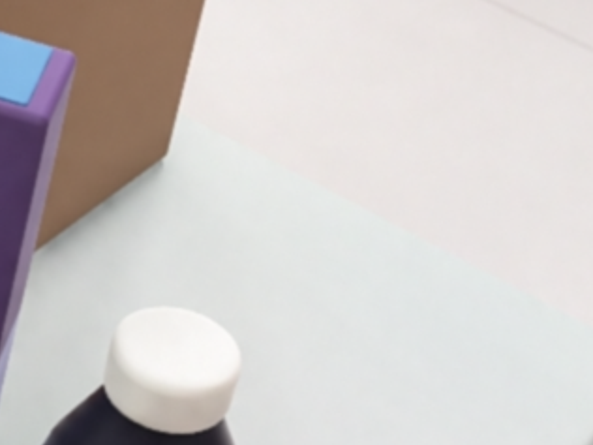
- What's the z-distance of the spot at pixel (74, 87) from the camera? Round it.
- 92 cm.
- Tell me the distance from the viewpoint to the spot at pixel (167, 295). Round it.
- 97 cm.
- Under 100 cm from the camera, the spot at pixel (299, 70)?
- No.
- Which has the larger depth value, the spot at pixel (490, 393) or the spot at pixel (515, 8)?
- The spot at pixel (515, 8).
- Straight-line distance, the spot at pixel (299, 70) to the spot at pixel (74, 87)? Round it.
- 120 cm.
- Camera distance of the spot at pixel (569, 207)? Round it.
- 203 cm.
